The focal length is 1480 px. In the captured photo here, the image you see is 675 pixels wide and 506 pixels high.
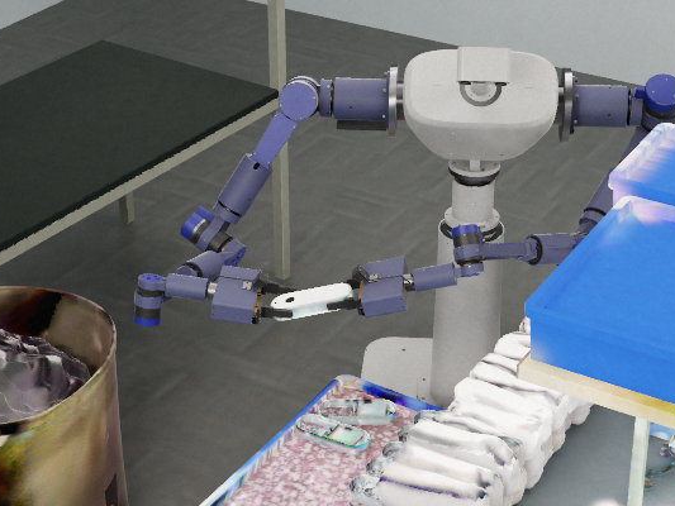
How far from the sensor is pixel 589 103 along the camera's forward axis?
3.237 meters

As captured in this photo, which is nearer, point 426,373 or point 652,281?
point 652,281

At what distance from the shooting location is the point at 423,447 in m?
2.767

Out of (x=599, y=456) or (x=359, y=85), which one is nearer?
(x=599, y=456)

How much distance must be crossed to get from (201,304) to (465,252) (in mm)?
2085

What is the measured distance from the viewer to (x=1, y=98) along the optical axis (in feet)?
15.065

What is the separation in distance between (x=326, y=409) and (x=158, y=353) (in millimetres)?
1374

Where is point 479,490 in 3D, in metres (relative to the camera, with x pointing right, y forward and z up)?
(0.253, 2.643, -0.424)

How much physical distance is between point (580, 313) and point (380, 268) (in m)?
0.698

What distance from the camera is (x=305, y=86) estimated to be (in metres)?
3.230

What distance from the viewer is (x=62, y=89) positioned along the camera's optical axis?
4650 mm

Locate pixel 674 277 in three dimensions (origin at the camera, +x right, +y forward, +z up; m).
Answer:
(0.562, 2.466, -0.041)

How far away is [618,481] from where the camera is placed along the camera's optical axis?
290.8 centimetres

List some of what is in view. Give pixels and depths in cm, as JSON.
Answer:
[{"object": "casing", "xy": [322, 297], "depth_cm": 298.2}, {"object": "wrapped packet", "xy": [510, 421], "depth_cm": 283.1}]

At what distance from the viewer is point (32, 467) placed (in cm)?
331.9

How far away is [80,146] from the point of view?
4.293 m

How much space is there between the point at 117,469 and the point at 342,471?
741 millimetres

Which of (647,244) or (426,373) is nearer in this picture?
(647,244)
